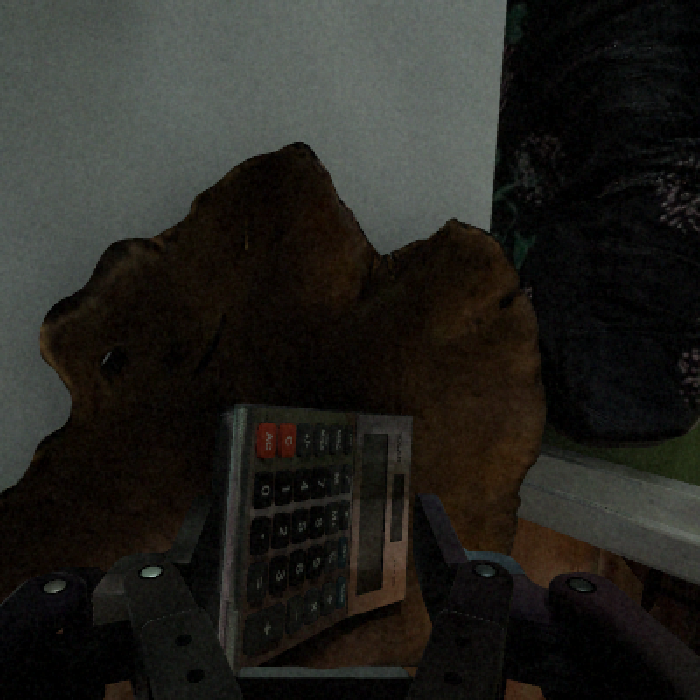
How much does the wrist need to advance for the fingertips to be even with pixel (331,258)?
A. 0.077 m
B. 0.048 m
A
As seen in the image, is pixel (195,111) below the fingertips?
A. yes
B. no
B
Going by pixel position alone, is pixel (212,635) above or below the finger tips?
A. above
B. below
B
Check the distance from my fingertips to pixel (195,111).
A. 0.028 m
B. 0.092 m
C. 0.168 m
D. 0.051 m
C
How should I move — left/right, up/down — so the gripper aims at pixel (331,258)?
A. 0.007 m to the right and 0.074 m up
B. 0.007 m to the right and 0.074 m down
A
